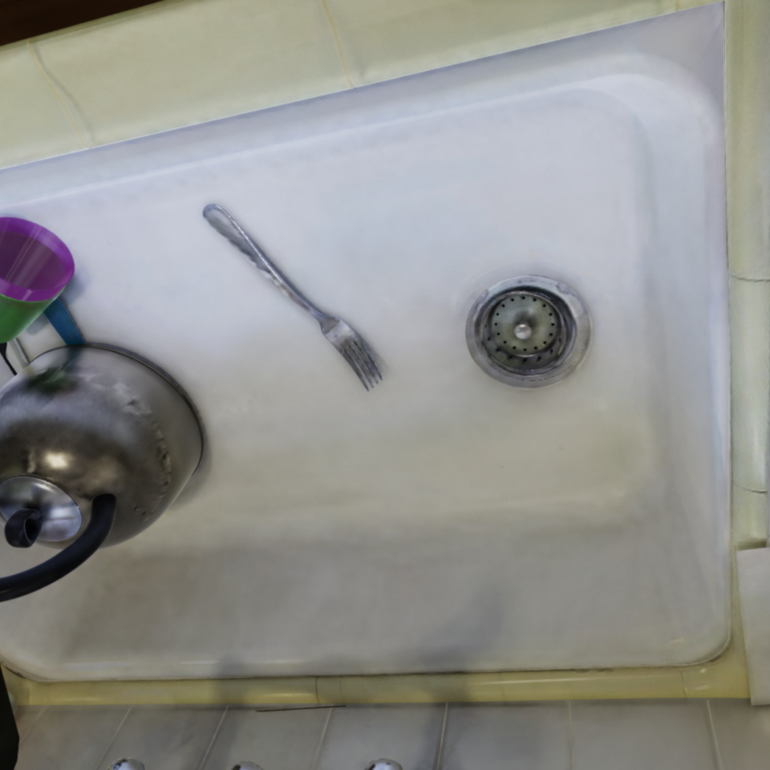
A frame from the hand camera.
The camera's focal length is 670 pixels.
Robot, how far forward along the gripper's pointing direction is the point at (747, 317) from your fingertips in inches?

The point at (747, 317): 12.1 in.

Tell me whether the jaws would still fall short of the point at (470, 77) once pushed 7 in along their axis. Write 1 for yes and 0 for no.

1

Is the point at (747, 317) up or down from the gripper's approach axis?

In the end effector's frame, the vertical direction toward the point at (747, 317) is down.

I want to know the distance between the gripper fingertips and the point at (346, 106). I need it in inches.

Approximately 13.5 in.

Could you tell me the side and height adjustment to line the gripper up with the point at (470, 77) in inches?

Correction is 0.6 in to the right and 3.3 in up.

